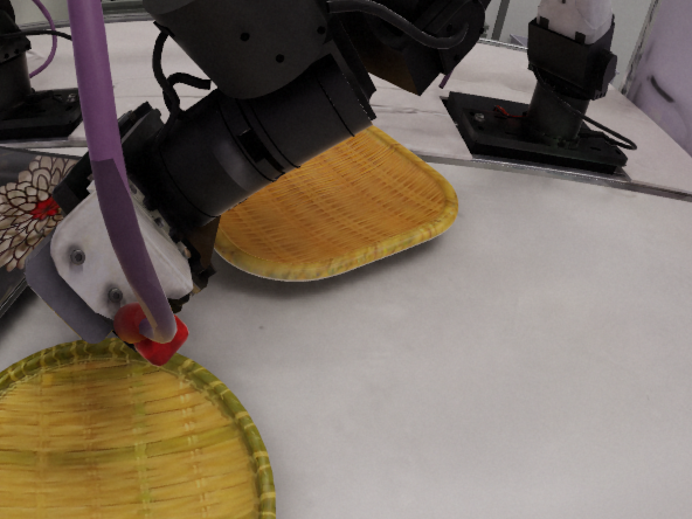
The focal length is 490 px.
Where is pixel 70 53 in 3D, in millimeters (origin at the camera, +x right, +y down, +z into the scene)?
(-423, -316, 622)

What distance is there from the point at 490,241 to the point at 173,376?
0.26 m

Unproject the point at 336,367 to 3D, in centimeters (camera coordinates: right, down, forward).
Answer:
(-0.6, 6.2, 27.8)

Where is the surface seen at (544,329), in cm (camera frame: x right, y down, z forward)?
(13.7, 4.8, 31.7)

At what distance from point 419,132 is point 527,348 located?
27.6cm

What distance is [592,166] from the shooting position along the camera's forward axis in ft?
1.67

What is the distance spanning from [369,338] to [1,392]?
0.720 feet

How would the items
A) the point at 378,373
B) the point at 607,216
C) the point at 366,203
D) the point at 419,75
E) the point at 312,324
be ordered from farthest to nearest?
the point at 607,216 → the point at 366,203 → the point at 312,324 → the point at 378,373 → the point at 419,75

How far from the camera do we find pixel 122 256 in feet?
0.30

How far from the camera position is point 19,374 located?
22.1 cm

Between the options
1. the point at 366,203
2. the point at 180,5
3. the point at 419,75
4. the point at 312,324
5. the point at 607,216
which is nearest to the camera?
the point at 180,5

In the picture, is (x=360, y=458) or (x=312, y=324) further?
(x=312, y=324)

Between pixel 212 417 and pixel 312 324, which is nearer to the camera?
pixel 212 417

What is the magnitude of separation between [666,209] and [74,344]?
0.58 metres

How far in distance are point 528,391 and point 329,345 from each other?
126mm

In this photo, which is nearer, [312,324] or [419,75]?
[419,75]

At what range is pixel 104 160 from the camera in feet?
0.26

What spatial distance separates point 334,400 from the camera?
0.26 metres

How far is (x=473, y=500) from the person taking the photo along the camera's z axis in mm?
222

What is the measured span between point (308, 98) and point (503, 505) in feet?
0.72

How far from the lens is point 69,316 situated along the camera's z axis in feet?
0.53

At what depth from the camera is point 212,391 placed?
232mm

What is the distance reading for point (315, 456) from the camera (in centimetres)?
23.5
